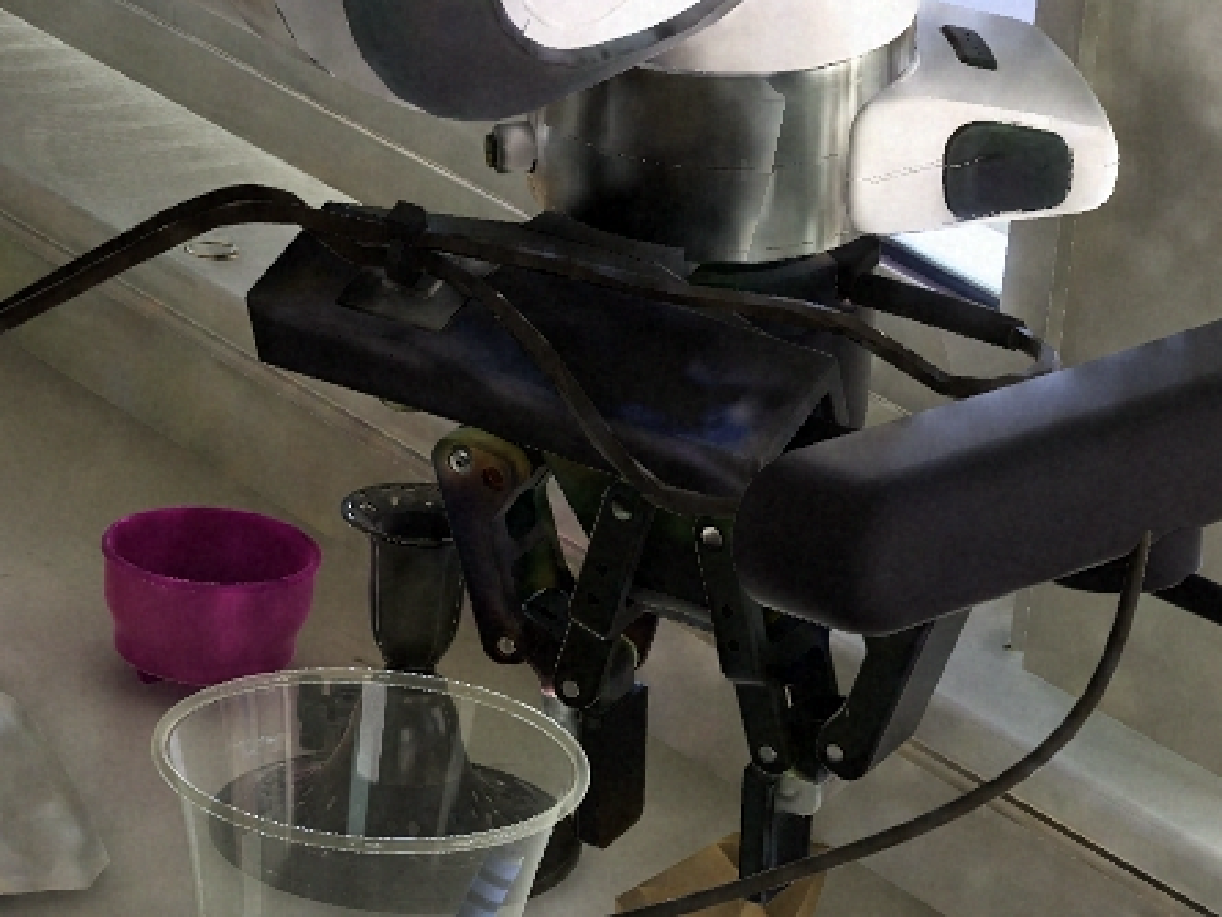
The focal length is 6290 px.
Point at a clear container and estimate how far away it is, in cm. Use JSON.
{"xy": [396, 748], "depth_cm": 141.1}
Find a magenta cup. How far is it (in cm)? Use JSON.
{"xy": [229, 624], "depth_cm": 165.3}
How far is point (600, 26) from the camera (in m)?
1.308
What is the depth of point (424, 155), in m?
1.827
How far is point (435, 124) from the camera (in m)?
1.820
